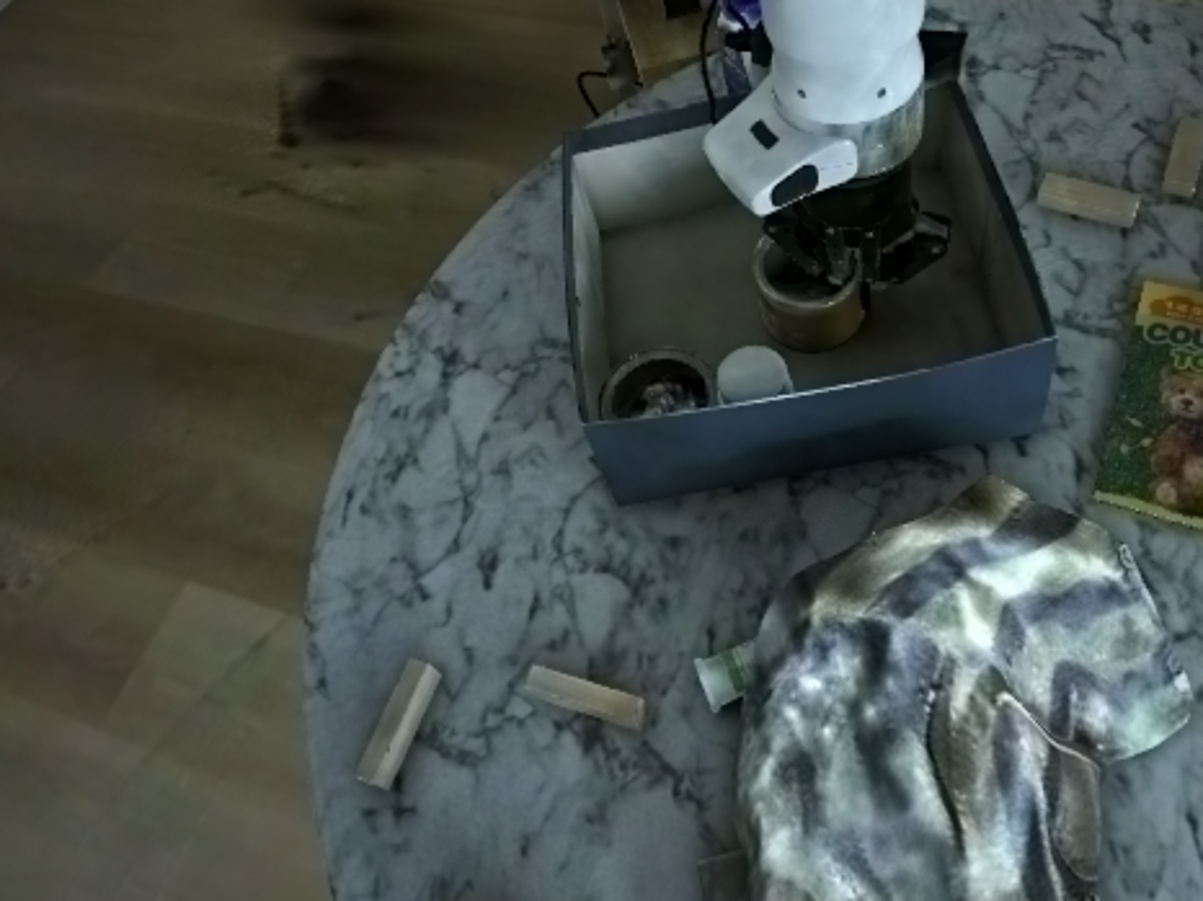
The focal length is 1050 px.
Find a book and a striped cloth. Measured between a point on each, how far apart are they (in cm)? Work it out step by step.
Book: pixel (1196, 383), depth ≈ 74.2 cm
Striped cloth: pixel (971, 690), depth ≈ 59.6 cm
Difference across the image ≈ 25.6 cm
Depth difference = 74.2 - 59.6 = 14.6 cm
Straight-line distance = sqrt(difference across the image^2 + depth difference^2) = sqrt(25.6^2 + 14.6^2) = 29.5 cm
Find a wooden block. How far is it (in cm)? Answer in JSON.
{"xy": [391, 757], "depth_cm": 65.5}
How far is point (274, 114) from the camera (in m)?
2.23
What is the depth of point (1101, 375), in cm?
76.2
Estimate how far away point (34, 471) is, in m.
1.77
